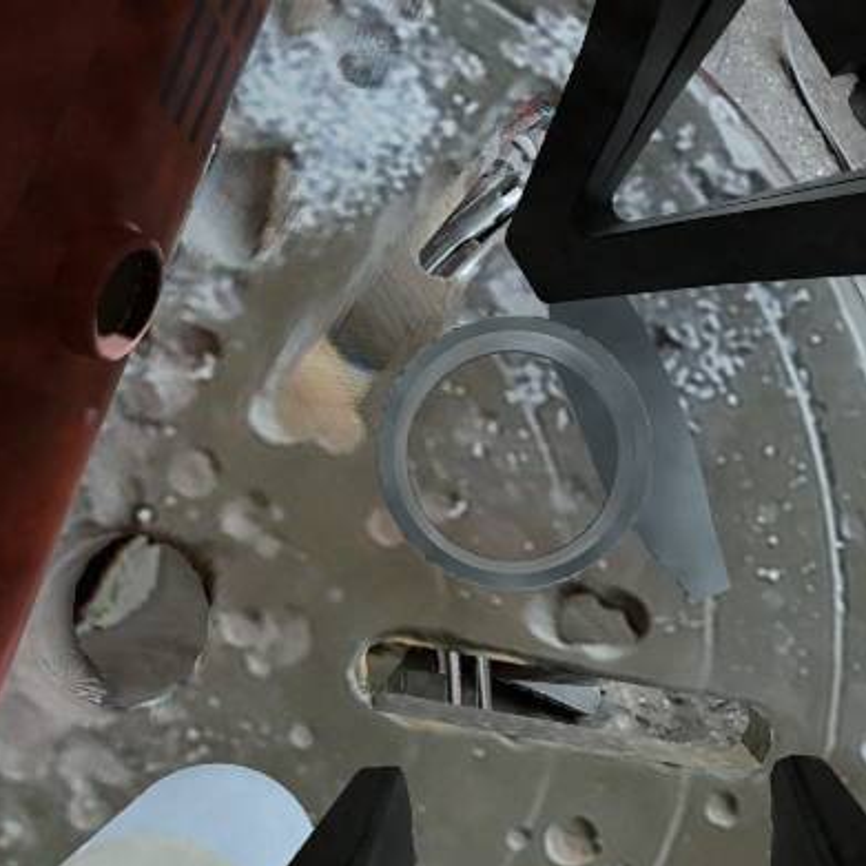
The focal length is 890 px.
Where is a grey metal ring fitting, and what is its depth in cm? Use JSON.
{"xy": [647, 464], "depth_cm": 12.8}
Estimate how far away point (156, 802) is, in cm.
13.0
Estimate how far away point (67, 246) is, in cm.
11.3
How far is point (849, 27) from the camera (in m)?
0.091
